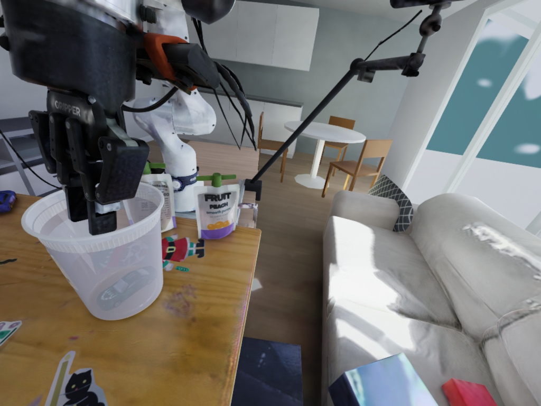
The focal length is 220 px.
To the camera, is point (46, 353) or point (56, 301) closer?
point (46, 353)

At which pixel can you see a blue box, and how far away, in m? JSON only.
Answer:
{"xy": [346, 395], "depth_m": 0.627}

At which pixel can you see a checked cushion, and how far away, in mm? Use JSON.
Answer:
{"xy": [404, 215], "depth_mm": 1545}

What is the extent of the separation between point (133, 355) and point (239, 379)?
58.0 centimetres

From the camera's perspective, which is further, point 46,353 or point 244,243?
point 244,243

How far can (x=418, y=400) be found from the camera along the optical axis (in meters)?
0.630

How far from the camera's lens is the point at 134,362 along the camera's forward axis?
8.93 inches

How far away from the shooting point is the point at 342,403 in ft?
2.107

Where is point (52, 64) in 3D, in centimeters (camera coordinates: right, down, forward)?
(-14.4, -9.2, 14.3)

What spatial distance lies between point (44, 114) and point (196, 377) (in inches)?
11.56

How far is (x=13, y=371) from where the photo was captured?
0.684ft

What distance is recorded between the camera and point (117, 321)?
0.854 feet

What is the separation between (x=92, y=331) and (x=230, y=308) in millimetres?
156

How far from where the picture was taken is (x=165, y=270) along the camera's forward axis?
333 millimetres

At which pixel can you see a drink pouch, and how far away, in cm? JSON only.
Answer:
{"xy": [217, 209], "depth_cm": 37.5}

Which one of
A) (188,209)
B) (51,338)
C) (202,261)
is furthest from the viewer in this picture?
(188,209)

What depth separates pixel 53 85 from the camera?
0.149 meters

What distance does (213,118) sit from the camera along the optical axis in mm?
716

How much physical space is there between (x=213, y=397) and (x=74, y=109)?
11.21 inches

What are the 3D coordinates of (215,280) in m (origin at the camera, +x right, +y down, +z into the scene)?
(-0.083, 0.118, 0.328)
